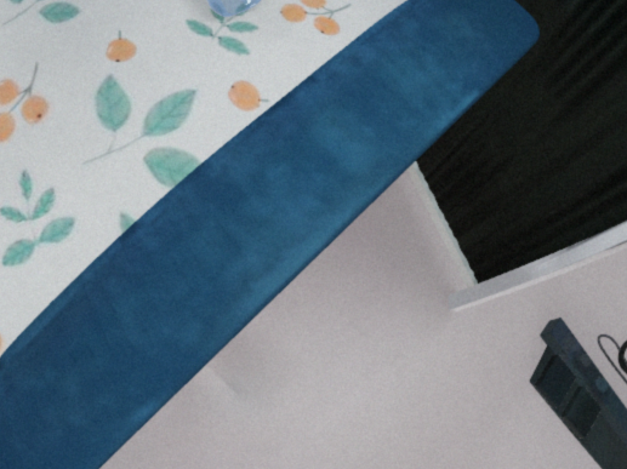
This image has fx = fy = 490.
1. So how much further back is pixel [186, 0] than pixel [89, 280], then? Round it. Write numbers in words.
Seven centimetres
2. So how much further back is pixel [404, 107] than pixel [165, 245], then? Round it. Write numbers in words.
Six centimetres
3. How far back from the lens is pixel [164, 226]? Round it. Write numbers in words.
Thirty centimetres
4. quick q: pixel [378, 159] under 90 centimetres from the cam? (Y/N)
Y
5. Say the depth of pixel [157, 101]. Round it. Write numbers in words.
Thirty-two centimetres
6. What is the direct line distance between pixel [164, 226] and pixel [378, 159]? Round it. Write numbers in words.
Sixteen centimetres
